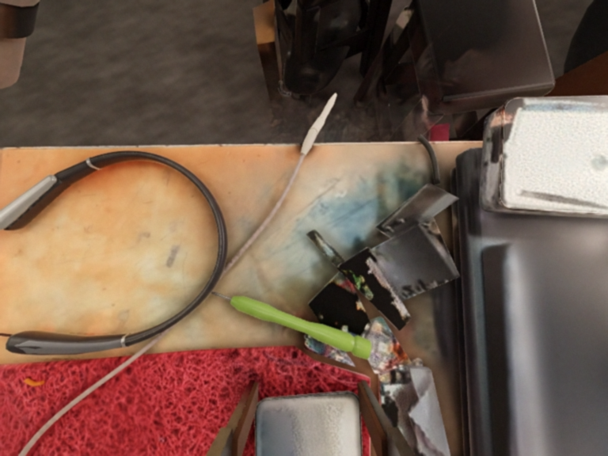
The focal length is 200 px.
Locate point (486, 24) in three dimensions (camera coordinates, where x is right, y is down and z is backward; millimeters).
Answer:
(471, -526, -505)

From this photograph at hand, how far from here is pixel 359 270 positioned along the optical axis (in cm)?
15.2

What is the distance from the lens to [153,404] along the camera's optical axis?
0.15m

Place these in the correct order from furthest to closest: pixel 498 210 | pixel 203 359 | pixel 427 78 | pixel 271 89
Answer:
pixel 271 89
pixel 427 78
pixel 203 359
pixel 498 210

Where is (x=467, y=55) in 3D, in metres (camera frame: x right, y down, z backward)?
(0.416, -0.438, -0.498)

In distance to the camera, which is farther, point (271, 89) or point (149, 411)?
point (271, 89)

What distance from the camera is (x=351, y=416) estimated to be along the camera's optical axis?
13.9 cm

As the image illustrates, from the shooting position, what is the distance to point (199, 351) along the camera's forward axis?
15.4 cm

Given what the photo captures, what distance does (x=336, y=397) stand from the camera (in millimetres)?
140

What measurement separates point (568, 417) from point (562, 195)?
0.483 ft

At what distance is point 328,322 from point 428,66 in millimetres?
673

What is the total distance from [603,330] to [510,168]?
5.16 inches

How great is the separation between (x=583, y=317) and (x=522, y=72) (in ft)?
2.24

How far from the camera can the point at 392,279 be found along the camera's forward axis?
6.00 inches

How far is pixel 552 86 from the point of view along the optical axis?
0.50 m

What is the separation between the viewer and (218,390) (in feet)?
0.49

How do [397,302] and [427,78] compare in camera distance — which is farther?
[427,78]
